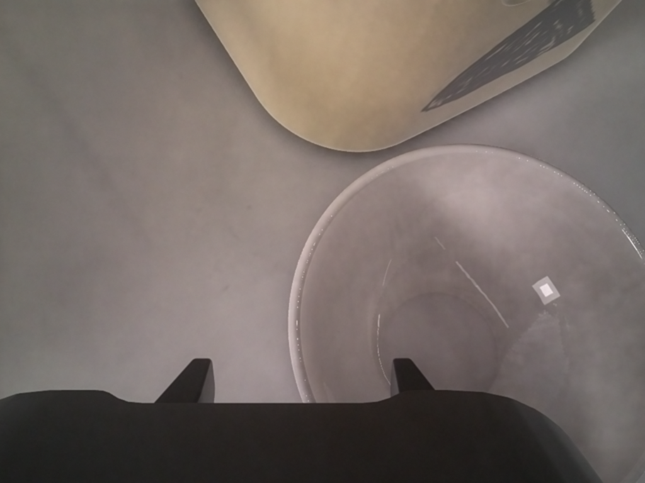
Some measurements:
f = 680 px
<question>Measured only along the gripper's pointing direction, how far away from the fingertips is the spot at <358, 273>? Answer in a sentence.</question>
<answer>Only counting the approach direction, the spot at <358, 273> is forward of the fingertip plane by 7 cm.</answer>
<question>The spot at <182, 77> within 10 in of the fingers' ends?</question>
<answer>Yes</answer>
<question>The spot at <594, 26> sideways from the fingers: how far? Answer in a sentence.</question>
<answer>Relative to the jaws, the side-to-side position of the spot at <594, 26> is 11 cm to the right.</answer>
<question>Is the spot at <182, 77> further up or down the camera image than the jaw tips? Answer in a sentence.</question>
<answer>The spot at <182, 77> is further up in the camera image.</answer>
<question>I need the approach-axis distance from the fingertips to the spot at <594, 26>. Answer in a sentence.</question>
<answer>For the fingertips to be even with the spot at <594, 26>, the arm must advance 14 cm.</answer>
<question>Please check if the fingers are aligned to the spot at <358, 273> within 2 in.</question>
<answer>Yes</answer>
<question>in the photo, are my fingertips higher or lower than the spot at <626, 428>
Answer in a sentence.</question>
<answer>The fingertips are higher in the photo.</answer>
